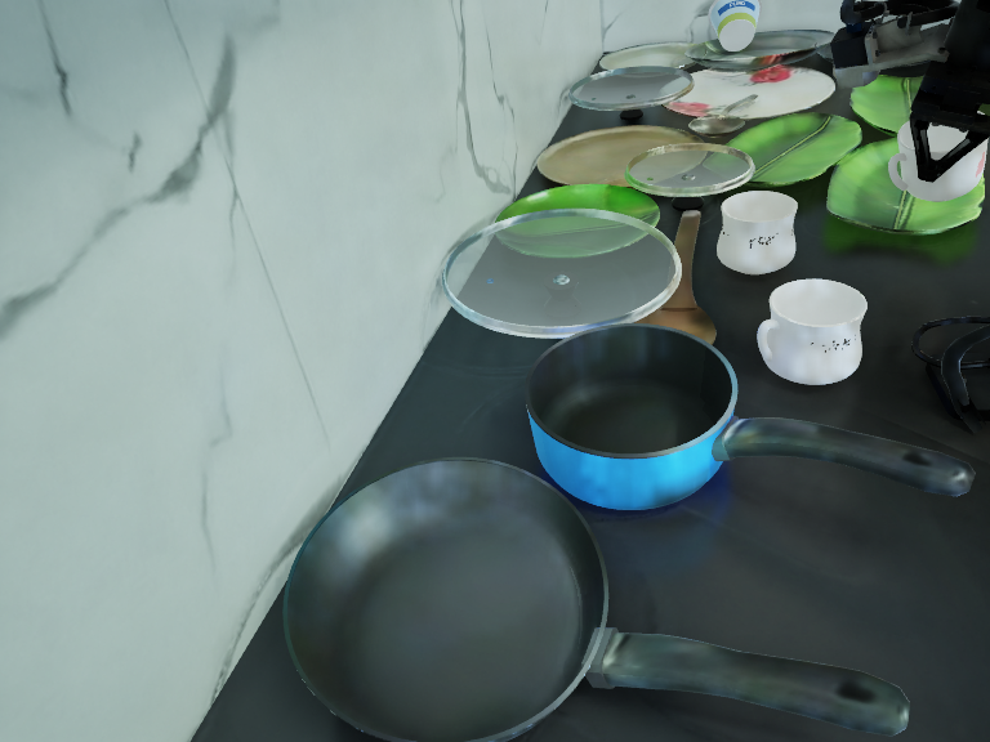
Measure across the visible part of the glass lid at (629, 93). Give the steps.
True size ~ 18.2 cm
Opposite edges: (569, 99), (693, 87)
Size in the image = sqrt((693 - 569)**2 + (99 - 87)**2) = 125 px
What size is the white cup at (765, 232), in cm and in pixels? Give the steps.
True size ~ 6.6 cm
Opposite edges: (722, 230), (793, 234)
Size in the image = sqrt((793 - 722)**2 + (234 - 230)**2) = 71 px
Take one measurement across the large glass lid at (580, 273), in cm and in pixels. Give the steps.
True size ~ 22.6 cm
Opposite edges: (442, 273), (681, 273)
Size in the image = 681 - 442 = 239 px
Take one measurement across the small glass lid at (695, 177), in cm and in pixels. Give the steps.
True size ~ 14.1 cm
Opposite edges: (623, 177), (751, 177)
Size in the image = 751 - 623 = 128 px
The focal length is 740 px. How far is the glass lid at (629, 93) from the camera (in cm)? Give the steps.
Depth = focal length * true size / size in the image = 740 * 18.2 / 125 = 107.7 cm
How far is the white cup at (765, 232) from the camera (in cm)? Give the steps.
Depth = focal length * true size / size in the image = 740 * 6.6 / 71 = 68.8 cm
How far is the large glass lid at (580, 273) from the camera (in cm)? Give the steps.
Depth = focal length * true size / size in the image = 740 * 22.6 / 239 = 70.0 cm
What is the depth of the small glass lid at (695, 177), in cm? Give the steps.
Depth = focal length * true size / size in the image = 740 * 14.1 / 128 = 81.5 cm
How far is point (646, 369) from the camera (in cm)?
60.3
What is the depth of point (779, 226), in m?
0.690
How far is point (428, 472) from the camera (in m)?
0.516
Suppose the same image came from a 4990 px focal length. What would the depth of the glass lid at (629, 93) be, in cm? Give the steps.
Depth = focal length * true size / size in the image = 4990 * 18.2 / 125 = 726.5 cm
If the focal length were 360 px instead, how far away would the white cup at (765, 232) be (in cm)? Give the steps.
Depth = focal length * true size / size in the image = 360 * 6.6 / 71 = 33.5 cm
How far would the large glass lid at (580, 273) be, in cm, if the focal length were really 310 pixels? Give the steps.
Depth = focal length * true size / size in the image = 310 * 22.6 / 239 = 29.3 cm
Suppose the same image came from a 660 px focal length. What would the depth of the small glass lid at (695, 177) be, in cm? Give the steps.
Depth = focal length * true size / size in the image = 660 * 14.1 / 128 = 72.7 cm
